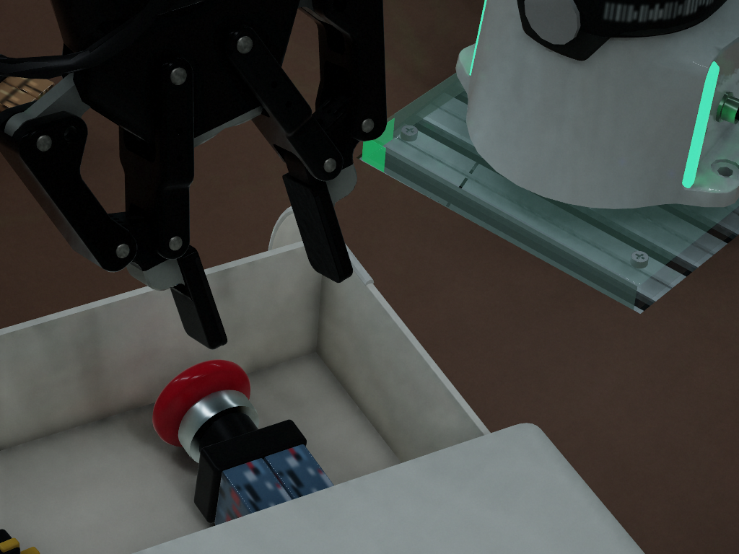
For this image, determine the depth of point column 703, row 76. Measure in m. Just the number. Answer: 1.43
Estimate the distance between the camera and point column 268, row 353. Measure in m. Just the number. Answer: 1.06
Check whether the distance from the camera to point column 517, row 74 is below 0.78 m. Yes or no? Answer: No
what depth is point column 242, row 174 at
Measure in m. Just the number. Answer: 1.51
